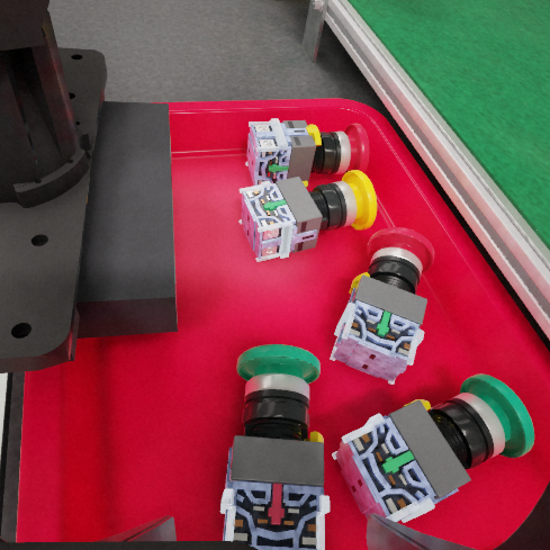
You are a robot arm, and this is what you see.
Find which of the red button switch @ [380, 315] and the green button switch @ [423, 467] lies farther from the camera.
the red button switch
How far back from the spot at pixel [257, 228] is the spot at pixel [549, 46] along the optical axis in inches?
5.0 inches
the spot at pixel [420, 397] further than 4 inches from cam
yes
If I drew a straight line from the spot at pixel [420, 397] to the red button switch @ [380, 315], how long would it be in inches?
1.9 inches
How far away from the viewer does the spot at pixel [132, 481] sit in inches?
7.4 inches
